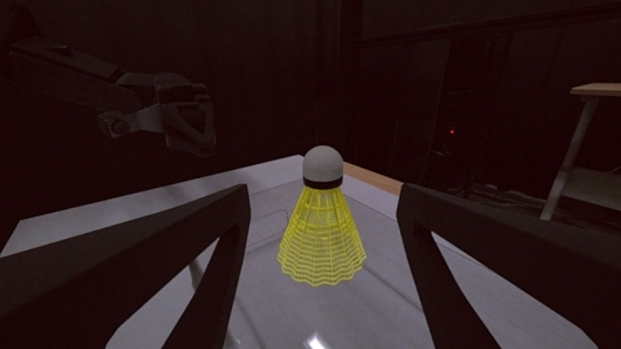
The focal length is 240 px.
measured fingertip distance to the yellow shuttlecock near (x=317, y=163)	5 centimeters
the spot at (x=104, y=85) lateral offset from the jaws	31 centimeters left
the spot at (x=94, y=222) approach-axis distance ahead of gripper	20 centimeters
Cam-frame gripper up/down to face the spot at (x=94, y=222)	down
the spot at (x=94, y=222) horizontal offset from tool tip	31 centimeters left
